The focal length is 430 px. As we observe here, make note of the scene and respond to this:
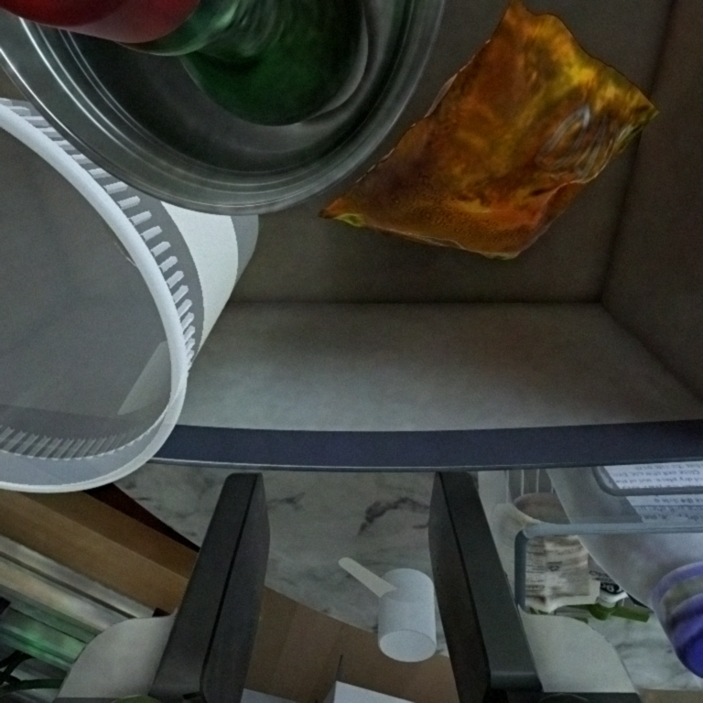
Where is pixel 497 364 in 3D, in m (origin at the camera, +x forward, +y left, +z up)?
(0.185, -0.064, -0.006)

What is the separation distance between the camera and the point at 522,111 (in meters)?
0.105

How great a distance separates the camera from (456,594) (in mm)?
68

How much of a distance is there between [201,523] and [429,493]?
188 mm

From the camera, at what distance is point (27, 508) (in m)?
0.408

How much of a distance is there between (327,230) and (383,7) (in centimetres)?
9.6

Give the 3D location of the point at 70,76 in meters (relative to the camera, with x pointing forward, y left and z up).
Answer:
(0.101, 0.067, 0.065)

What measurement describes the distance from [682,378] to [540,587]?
0.222 meters

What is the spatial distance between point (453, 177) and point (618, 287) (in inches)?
5.23

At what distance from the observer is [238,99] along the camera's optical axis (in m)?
0.103

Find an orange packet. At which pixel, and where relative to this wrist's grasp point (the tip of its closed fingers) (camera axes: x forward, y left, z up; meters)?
[515,90], offset (0.009, -0.038, 0.093)

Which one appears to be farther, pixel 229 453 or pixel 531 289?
pixel 531 289

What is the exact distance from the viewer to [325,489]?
0.318 m

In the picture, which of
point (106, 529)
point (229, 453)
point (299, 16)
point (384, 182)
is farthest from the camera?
point (106, 529)

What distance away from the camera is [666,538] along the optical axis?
15.6 cm

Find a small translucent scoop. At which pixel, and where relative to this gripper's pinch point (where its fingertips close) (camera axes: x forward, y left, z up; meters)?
[405, 607], offset (0.231, -0.041, -0.162)

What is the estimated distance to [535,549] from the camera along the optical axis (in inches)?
11.34

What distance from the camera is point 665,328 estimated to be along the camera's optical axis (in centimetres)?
17.2

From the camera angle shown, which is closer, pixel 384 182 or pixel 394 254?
pixel 384 182
